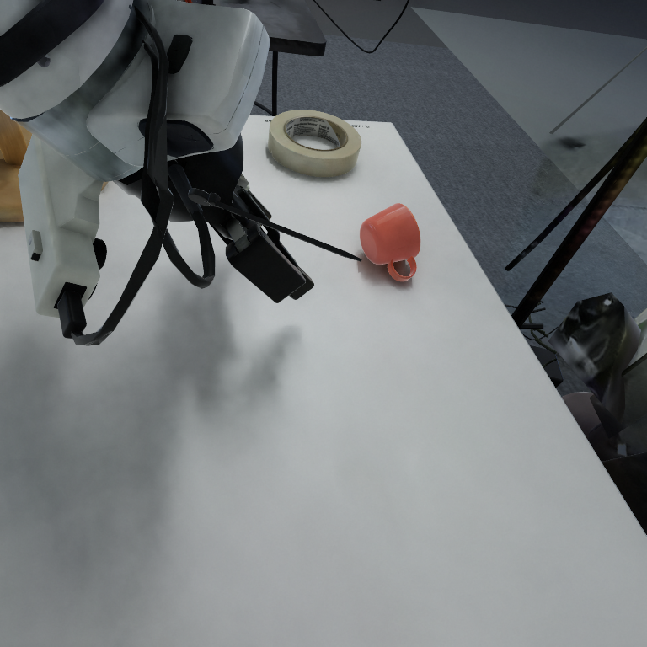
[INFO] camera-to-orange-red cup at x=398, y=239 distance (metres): 0.422
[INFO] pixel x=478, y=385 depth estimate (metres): 0.381
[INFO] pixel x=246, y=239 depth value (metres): 0.276
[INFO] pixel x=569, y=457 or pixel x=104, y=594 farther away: pixel x=569, y=457
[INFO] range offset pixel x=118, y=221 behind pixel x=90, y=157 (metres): 0.208
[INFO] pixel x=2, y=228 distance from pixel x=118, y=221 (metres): 0.096
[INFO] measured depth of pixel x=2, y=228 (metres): 0.399
